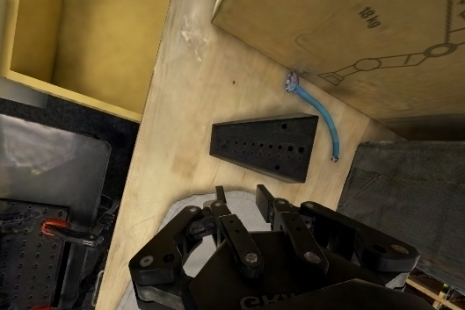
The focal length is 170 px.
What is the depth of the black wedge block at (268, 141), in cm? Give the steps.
Real size: about 19.7 cm
Opposite edges: (211, 130), (312, 151)
Size in pixels = sqrt((312 - 211)^2 + (151 - 130)^2) = 103 px
Distance from the camera = focal length * real size / size in pixels = 170 * 19.7 / 103 = 32.5 cm
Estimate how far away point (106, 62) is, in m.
0.37
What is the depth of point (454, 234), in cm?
27.6
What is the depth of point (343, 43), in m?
0.23
